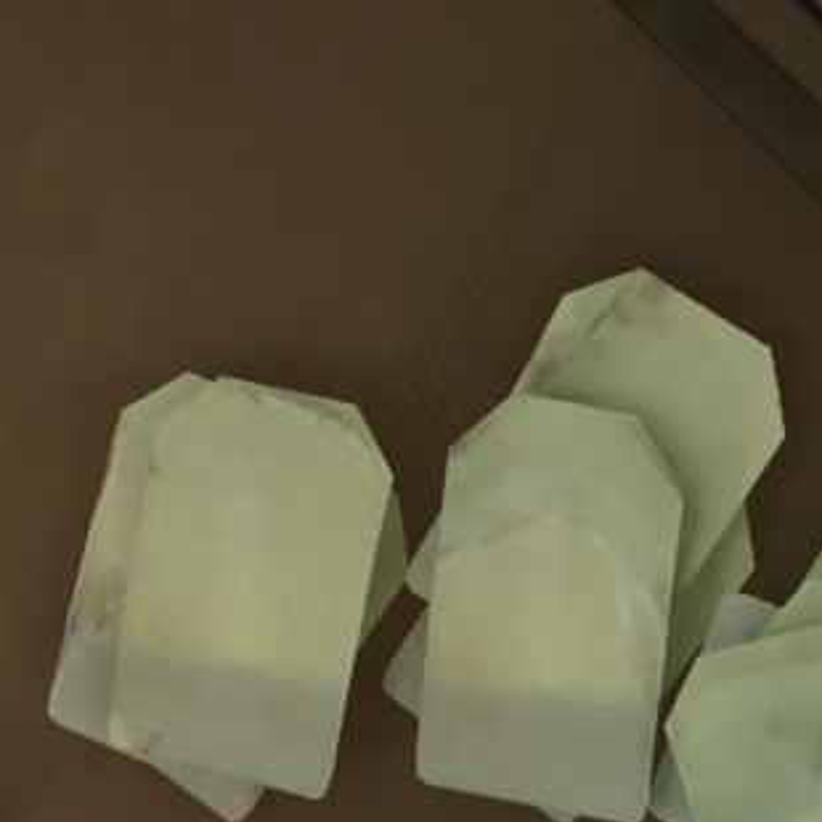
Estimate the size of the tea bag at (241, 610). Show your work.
True size ~ 6.1 cm
Edge pixels: (209, 770), (287, 390)
Size in pixels = sqrt((287 - 209)**2 + (770 - 390)**2) = 388 px
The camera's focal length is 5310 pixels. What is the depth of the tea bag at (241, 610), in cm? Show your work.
Distance from the camera = focal length * true size / size in pixels = 5310 * 6.1 / 388 = 83.5 cm
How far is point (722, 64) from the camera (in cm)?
77.6
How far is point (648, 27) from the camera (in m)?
0.785
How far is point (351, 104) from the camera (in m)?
0.807
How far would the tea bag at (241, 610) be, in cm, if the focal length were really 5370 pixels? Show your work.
Distance from the camera = focal length * true size / size in pixels = 5370 * 6.1 / 388 = 84.4 cm
